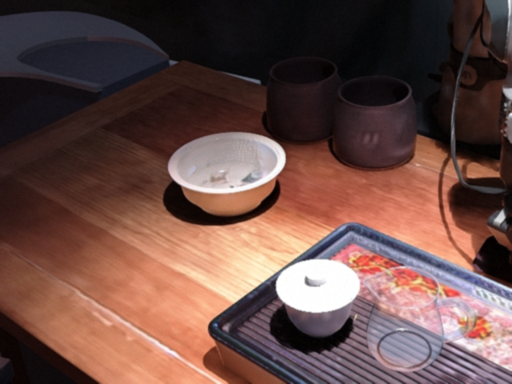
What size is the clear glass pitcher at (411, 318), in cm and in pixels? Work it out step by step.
Physical span ~ 10.0 cm
Edges: (376, 274), (439, 353)
Span in the image = sqrt((439 - 376)**2 + (353 - 274)**2) = 101 px
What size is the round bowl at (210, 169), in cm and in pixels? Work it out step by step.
Physical span ~ 15.4 cm
Edges: (169, 174), (277, 174)
Span in the image = 277 - 169 = 108 px
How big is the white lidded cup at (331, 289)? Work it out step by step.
Physical span ~ 8.5 cm
Edges: (287, 311), (358, 277)
Span in the image = sqrt((358 - 287)**2 + (311 - 277)**2) = 79 px
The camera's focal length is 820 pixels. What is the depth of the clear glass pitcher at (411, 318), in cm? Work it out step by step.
Distance from the camera = focal length * physical span / span in the image = 820 * 10.0 / 101 = 81.2 cm
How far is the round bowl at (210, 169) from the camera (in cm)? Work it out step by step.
Distance from the camera = focal length * physical span / span in the image = 820 * 15.4 / 108 = 116.9 cm
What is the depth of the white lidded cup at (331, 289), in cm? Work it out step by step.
Distance from the camera = focal length * physical span / span in the image = 820 * 8.5 / 79 = 88.2 cm
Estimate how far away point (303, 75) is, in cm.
140.6
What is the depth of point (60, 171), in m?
1.33
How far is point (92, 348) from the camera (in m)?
0.97
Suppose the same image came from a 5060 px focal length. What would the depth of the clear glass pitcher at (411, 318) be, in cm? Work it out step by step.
Distance from the camera = focal length * physical span / span in the image = 5060 * 10.0 / 101 = 501.0 cm
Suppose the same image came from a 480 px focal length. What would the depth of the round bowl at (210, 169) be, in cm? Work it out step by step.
Distance from the camera = focal length * physical span / span in the image = 480 * 15.4 / 108 = 68.4 cm
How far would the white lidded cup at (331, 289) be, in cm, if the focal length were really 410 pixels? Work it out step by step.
Distance from the camera = focal length * physical span / span in the image = 410 * 8.5 / 79 = 44.1 cm
